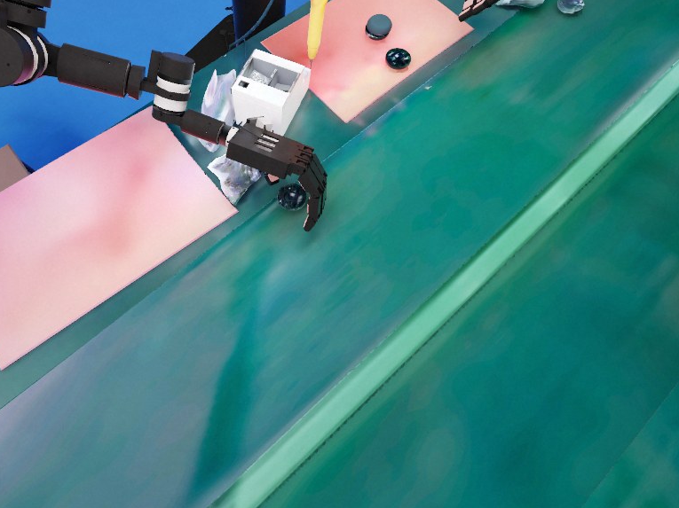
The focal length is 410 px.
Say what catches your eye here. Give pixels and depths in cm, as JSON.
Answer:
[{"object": "white box", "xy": [288, 83], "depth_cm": 96.6}]

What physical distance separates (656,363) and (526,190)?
16.73 inches

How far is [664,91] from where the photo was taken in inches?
48.77

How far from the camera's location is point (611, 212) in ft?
3.64

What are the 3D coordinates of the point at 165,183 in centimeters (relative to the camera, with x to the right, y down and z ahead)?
(-43.3, -17.5, 93.1)

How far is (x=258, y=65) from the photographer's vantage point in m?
0.94

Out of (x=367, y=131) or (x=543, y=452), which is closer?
(x=543, y=452)

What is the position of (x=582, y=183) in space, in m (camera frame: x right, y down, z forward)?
(0.557, -0.179, 1.109)

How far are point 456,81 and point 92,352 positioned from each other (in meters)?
1.14

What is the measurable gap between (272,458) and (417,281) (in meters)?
0.47

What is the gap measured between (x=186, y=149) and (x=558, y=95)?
1.00m

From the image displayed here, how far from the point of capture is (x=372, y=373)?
0.89 metres

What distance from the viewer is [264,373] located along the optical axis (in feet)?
2.82

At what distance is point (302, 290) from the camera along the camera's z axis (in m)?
0.92

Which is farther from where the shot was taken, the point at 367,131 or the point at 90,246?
the point at 367,131

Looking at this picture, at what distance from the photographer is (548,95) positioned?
1.19 metres

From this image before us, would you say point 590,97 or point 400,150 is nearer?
point 400,150

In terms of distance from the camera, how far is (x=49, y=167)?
889 mm
